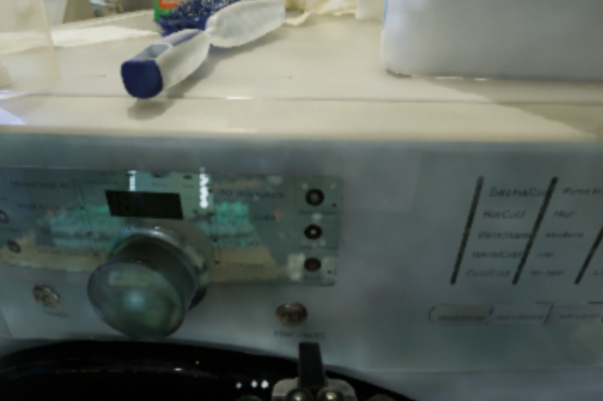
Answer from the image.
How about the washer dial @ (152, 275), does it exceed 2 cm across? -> yes
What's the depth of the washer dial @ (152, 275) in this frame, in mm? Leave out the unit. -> 150
